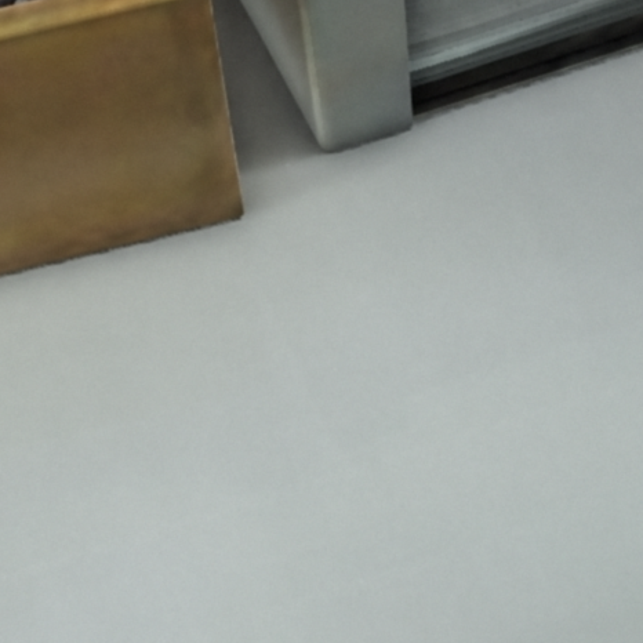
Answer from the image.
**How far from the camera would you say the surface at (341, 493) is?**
31.1 centimetres

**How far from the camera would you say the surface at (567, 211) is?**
35.0 centimetres

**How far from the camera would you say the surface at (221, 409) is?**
32.5 centimetres

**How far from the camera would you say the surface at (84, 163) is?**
33.2 centimetres

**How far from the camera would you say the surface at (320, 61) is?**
34.4 centimetres

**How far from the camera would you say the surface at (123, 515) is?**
31.1 centimetres

